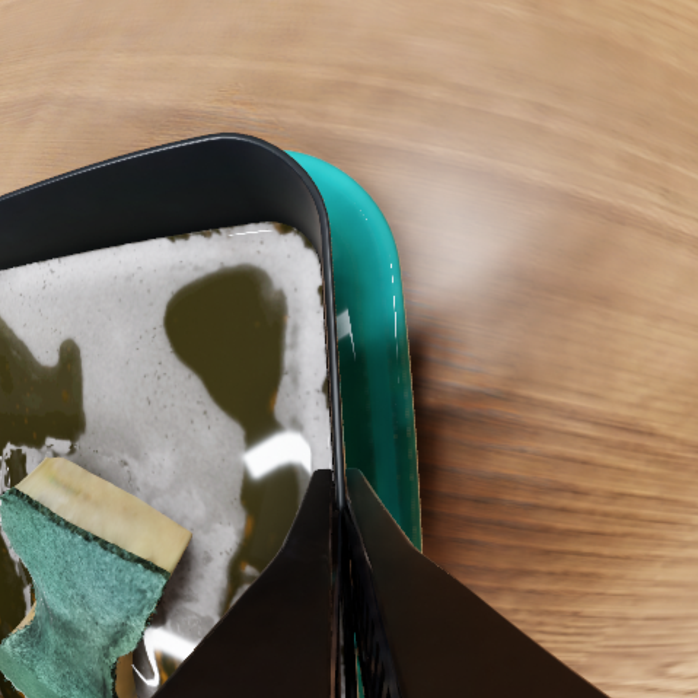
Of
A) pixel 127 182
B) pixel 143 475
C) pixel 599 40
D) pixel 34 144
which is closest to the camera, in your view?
pixel 127 182

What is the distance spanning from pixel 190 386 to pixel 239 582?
0.185 feet

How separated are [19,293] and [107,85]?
0.399ft

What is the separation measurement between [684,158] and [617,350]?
9.4 cm

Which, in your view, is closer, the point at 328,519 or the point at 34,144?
the point at 328,519

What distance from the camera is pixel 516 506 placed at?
170 millimetres

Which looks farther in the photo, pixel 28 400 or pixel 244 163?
pixel 28 400

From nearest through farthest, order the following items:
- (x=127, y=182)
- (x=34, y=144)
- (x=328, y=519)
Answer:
(x=328, y=519) → (x=127, y=182) → (x=34, y=144)

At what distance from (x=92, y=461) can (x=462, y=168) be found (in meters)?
0.17

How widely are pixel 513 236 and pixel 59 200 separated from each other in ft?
0.50

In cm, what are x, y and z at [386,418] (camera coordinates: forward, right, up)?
(15.9, 1.3, -2.4)

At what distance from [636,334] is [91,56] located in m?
0.29

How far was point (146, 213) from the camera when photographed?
109mm

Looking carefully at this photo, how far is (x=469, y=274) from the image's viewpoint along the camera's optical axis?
0.553ft

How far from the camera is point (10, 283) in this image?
13.1cm

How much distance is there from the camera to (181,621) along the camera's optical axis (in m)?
0.12

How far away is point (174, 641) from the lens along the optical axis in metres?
0.12

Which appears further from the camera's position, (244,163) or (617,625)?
(617,625)

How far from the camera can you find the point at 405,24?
16.6cm

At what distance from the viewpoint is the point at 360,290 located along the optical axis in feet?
0.55

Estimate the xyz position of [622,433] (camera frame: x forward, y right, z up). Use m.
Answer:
(0.165, 0.111, -0.035)

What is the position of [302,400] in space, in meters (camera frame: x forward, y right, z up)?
(0.116, -0.012, -0.013)

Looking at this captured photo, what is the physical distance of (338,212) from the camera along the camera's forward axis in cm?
16.1
